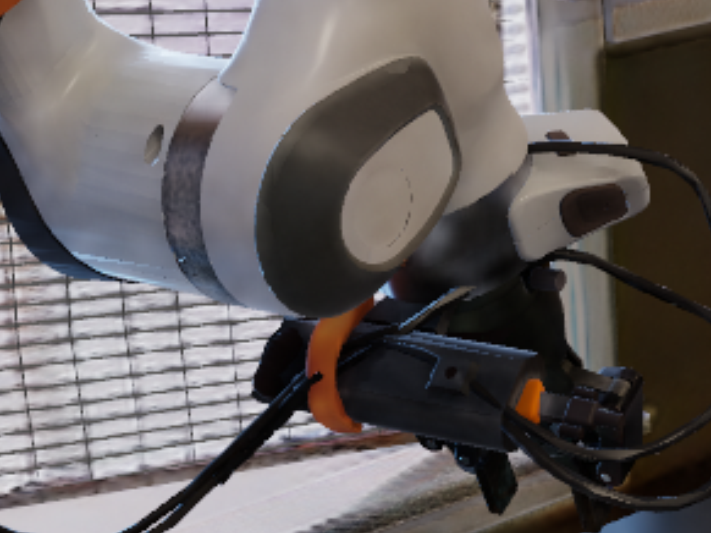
What's the range from the camera to the point at column 536, row 514? Reply in plain English.
The distance from the camera to the point at column 536, row 514 is 1.875 m.
Give an estimate of the distance between the point at column 604, row 240 and the point at column 536, row 514. Reply in plain English.
The direct distance between the point at column 604, row 240 and the point at column 536, row 514 works out to 0.299 m.
Depth of the point at column 267, row 145 from the viewer? Reply in plain English.
The estimated depth of the point at column 267, row 145 from the camera is 0.661 m.
Which sits in front relative to the camera, the point at column 604, row 240 or the point at column 296, row 377? Reply in plain English.
Looking at the point at column 604, row 240 and the point at column 296, row 377, the camera sits closer to the point at column 296, row 377.
Check: the point at column 199, row 106 nearer than 0.4 m to camera?
No.
how far away is the point at column 199, row 106 from the point at column 296, row 377
Reply in plain English.
The estimated distance from the point at column 199, row 106 to the point at column 296, row 377 is 0.142 m.
Q: distance between the point at column 267, row 145 and the point at column 323, row 130? Reply in plain English.
Taking depth into account, the point at column 267, row 145 and the point at column 323, row 130 are 0.021 m apart.
For this image, determine the depth of the point at column 323, row 130. Reply in plain English.
Seen from the camera, the point at column 323, row 130 lies at a depth of 0.664 m.
